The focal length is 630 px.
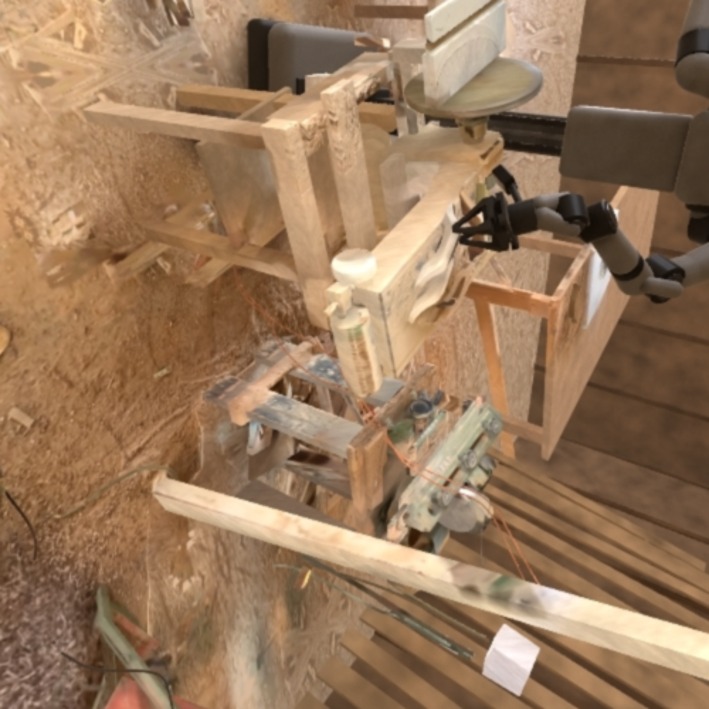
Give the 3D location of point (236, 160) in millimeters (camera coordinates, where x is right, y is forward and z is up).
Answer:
(-273, 1452, 447)

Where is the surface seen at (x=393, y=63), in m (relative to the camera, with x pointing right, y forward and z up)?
(0.079, 1.254, 0.592)

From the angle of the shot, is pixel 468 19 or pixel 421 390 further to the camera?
pixel 421 390

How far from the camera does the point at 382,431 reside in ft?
5.68

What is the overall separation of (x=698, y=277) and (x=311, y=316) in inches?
32.31

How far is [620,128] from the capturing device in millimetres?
1415

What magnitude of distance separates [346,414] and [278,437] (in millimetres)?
432

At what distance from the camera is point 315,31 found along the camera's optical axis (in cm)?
176.1

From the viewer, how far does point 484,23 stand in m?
1.15

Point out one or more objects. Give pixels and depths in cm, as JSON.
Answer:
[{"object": "white rectangular board", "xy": [454, 46], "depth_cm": 108.5}, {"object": "grey sanding disc", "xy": [501, 87], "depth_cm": 112.9}]

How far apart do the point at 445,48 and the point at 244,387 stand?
1319 mm

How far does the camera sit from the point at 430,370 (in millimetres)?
1954

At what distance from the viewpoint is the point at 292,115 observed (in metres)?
1.13

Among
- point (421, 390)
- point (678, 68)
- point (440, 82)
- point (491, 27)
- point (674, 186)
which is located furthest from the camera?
point (421, 390)

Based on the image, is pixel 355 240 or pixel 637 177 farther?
pixel 637 177

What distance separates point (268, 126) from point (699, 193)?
945 mm

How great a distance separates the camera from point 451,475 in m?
1.79

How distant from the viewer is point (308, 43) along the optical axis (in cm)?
173.9
